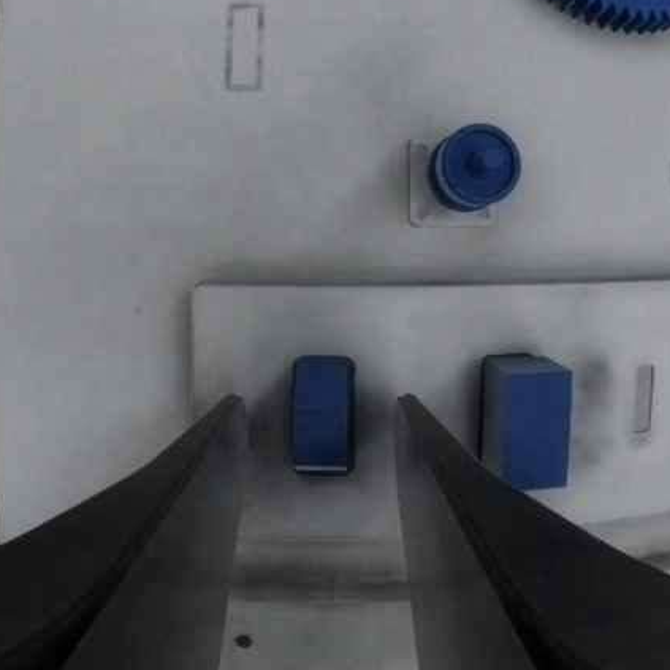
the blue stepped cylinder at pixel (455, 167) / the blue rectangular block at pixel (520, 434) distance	4.6cm
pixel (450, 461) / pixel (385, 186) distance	6.5cm
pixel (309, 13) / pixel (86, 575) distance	11.3cm
